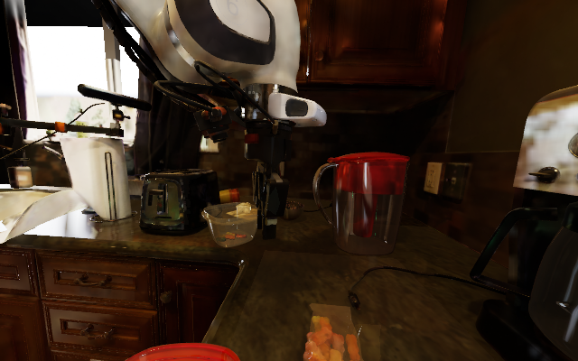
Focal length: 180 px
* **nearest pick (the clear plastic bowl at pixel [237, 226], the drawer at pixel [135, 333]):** The clear plastic bowl.
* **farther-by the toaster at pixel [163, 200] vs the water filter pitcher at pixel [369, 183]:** 107 millimetres.
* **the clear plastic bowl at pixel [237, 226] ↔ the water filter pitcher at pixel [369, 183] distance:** 349 millimetres.
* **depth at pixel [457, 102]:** 629 millimetres.
